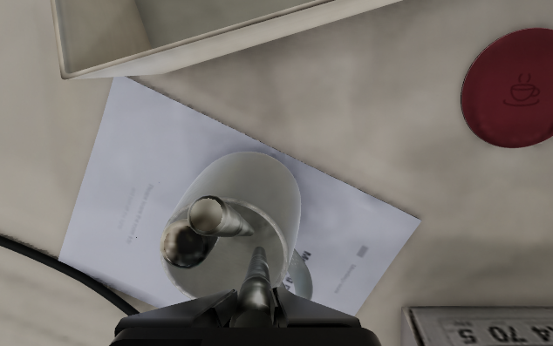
<question>How much distance separates the camera from the spot at pixel (x=365, y=251)?
[A] 15.0 cm
[B] 31.5 cm</question>
<answer>B</answer>
<question>I'd like the distance from the camera to the red round coaster near (x=526, y=110).
[A] 26.1 cm
[B] 43.3 cm
[C] 72.0 cm</question>
<answer>A</answer>
<question>Is the spot at pixel (x=133, y=293) more than 20 cm from where the picture was taken?
[A] Yes
[B] No</question>
<answer>A</answer>
<question>Looking at this photo, is the spot at pixel (x=457, y=319) or the spot at pixel (x=263, y=197) farther from where the picture was taken?
[A] the spot at pixel (x=263, y=197)
[B] the spot at pixel (x=457, y=319)</question>
<answer>B</answer>
<question>Check whether the distance from the camera to the spot at pixel (x=183, y=50) exceeds 30 cm.
[A] No
[B] Yes</question>
<answer>A</answer>
<question>Say whether the spot at pixel (x=491, y=111) is located less than 10 cm from the camera that shot this.
[A] Yes
[B] No</question>
<answer>B</answer>
